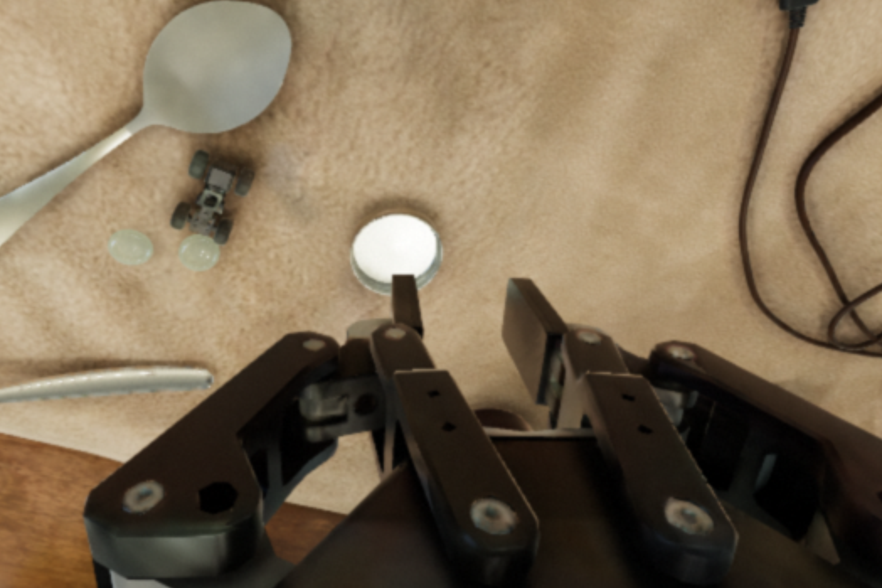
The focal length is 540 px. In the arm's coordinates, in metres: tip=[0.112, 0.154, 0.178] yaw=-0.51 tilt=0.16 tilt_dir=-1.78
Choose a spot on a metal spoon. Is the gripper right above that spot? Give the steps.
Metal spoon: pixel (243, 66)
Spot straight below the gripper: (422, 201)
Gap right in the picture ≈ -0.075 m
Gap up in the picture ≈ 0.057 m
Picture right, in the arm's axes = (cos(yaw), sin(yaw)) = (cos(-0.51), sin(-0.51)) = (0.873, -0.488)
Picture up, in the arm's axes = (-sin(yaw), cos(yaw)) = (0.488, 0.873)
Move = gap right × picture right + gap up × picture up = -0.075 × (0.873, -0.488) + 0.057 × (0.488, 0.873) = (-0.038, 0.086) m
Target = tip + move = (0.112, 0.154) + (-0.038, 0.086) = (0.074, 0.240) m
Length of the move = √((-0.038)² + 0.086²) = 0.094 m
Lined up (within 0.02 m)? 0.094 ≥ 0.02, so no
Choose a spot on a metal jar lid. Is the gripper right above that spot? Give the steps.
Metal jar lid: pixel (401, 236)
Spot straight below the gripper: (422, 201)
Gap right in the picture ≈ -0.009 m
Gap up in the picture ≈ -0.017 m
Picture right, in the arm's axes = (cos(yaw), sin(yaw)) = (cos(-0.51), sin(-0.51)) = (0.873, -0.488)
Picture up, in the arm's axes = (-sin(yaw), cos(yaw)) = (0.488, 0.873)
Move = gap right × picture right + gap up × picture up = -0.009 × (0.873, -0.488) + (-0.017) × (0.488, 0.873) = (-0.016, -0.010) m
Target = tip + move = (0.112, 0.154) + (-0.016, -0.010) = (0.096, 0.144) m
Length of the move = √((-0.016)² + (-0.010)²) = 0.019 m
Lined up (within 0.02 m)? 0.019 < 0.02, so yes
